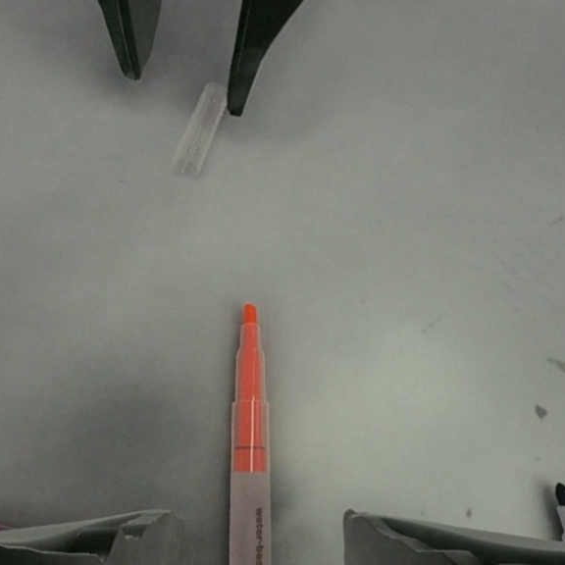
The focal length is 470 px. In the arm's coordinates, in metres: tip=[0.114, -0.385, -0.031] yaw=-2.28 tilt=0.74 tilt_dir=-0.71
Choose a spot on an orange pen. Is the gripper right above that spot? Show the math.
Orange pen: at (252, 531)
Spot straight below the gripper: (256, 498)
Offset right in the image ≈ -0.002 m
Offset up in the image ≈ -0.007 m
Image right, in the arm's axes = (cos(yaw), sin(yaw)) = (cos(-2.28), sin(-2.28)) = (-0.651, -0.759)
Image up, in the arm's axes = (-sin(yaw), cos(yaw)) = (0.759, -0.651)
Move = offset right × image right + offset up × image up = -0.002 × (-0.651, -0.759) + (-0.007) × (0.759, -0.651) = (-0.004, 0.006) m
New position = tip + move = (0.114, -0.385) + (-0.004, 0.006) = (0.110, -0.379) m
Distance to move = √((-0.004)² + 0.006²) = 0.007 m
Lined up (within 0.02 m)? 0.007 < 0.02, so yes
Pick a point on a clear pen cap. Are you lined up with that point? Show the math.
Clear pen cap: at (201, 139)
Spot straight below the gripper: (256, 498)
Offset right in the image ≈ -0.018 m
Offset up in the image ≈ 0.110 m
Image right, in the arm's axes = (cos(yaw), sin(yaw)) = (cos(-2.28), sin(-2.28)) = (-0.651, -0.759)
Image up, in the arm's axes = (-sin(yaw), cos(yaw)) = (0.759, -0.651)
Move = offset right × image right + offset up × image up = -0.018 × (-0.651, -0.759) + 0.110 × (0.759, -0.651) = (0.095, -0.058) m
New position = tip + move = (0.114, -0.385) + (0.095, -0.058) = (0.209, -0.443) m
Distance to move = √(0.095² + (-0.058)²) = 0.111 m
Lined up (within 0.02 m)? 0.111 ≥ 0.02, so no
